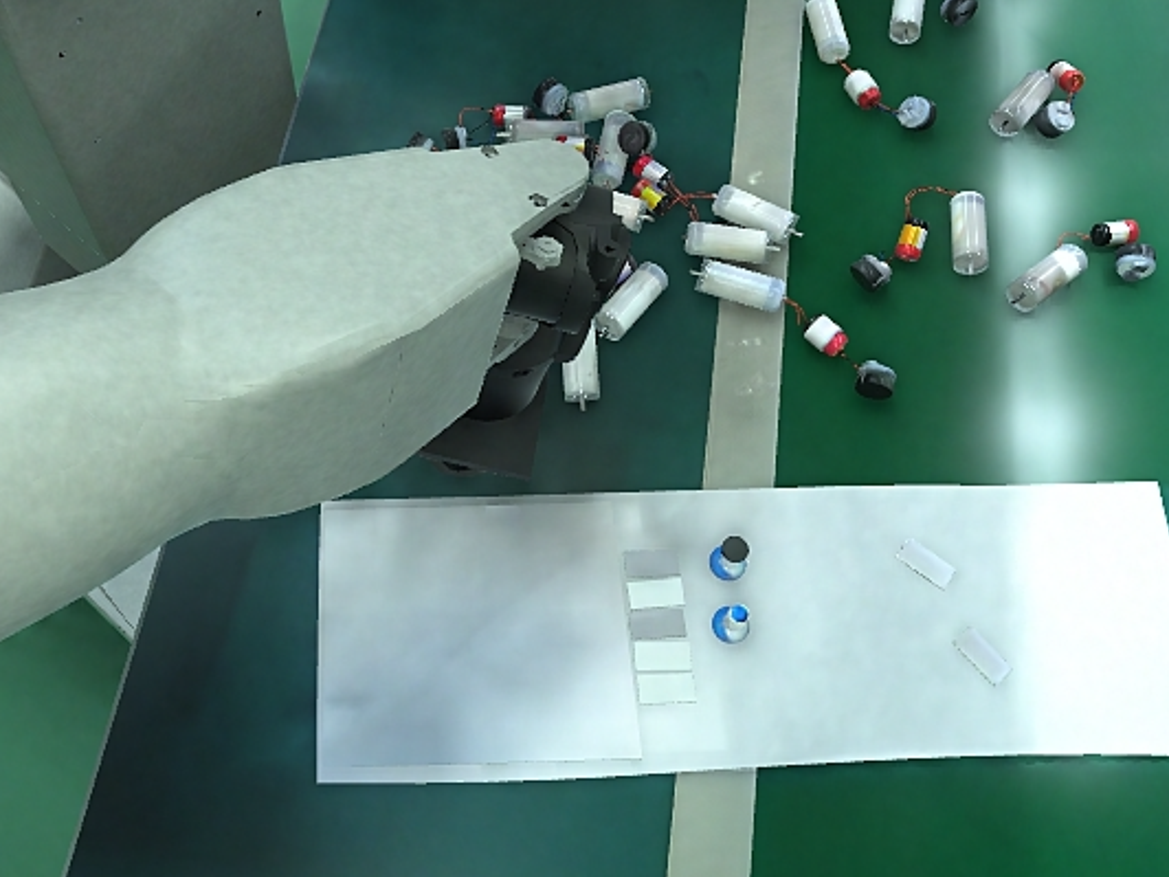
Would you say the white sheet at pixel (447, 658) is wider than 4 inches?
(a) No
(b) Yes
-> b
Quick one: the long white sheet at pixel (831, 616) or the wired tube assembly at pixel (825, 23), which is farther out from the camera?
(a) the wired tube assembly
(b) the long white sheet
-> a
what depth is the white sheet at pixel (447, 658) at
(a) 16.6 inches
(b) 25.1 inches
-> b
